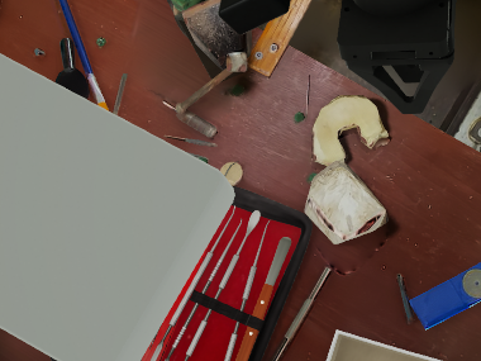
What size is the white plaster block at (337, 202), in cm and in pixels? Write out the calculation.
Actual span ≈ 7.0 cm
Edge pixels: (316, 176), (364, 234)
Span in pixels = sqrt((364 - 316)^2 + (234 - 176)^2) = 75 px
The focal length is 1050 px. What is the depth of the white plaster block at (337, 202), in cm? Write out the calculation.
Depth = focal length * actual span / span in pixels = 1050 * 7.0 / 75 = 98.0 cm
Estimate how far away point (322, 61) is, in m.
1.169
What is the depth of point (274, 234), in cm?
95.1
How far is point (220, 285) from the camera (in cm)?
93.7
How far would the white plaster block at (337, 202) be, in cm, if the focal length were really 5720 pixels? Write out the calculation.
Depth = focal length * actual span / span in pixels = 5720 * 7.0 / 75 = 533.9 cm
